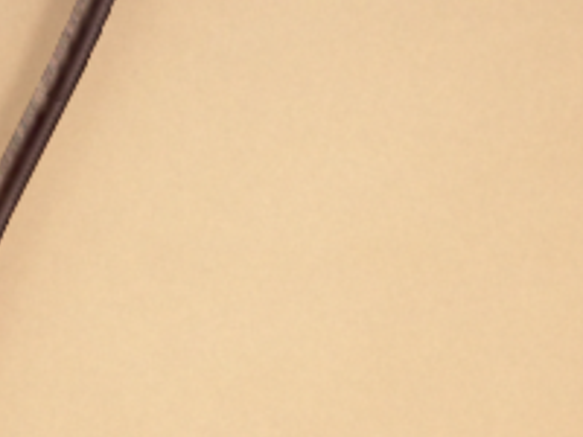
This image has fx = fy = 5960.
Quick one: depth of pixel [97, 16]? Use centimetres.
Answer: About 96.6 centimetres.
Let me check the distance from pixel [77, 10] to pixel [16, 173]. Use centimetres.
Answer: About 2.9 centimetres.
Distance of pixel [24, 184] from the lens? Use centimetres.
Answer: About 97.7 centimetres.
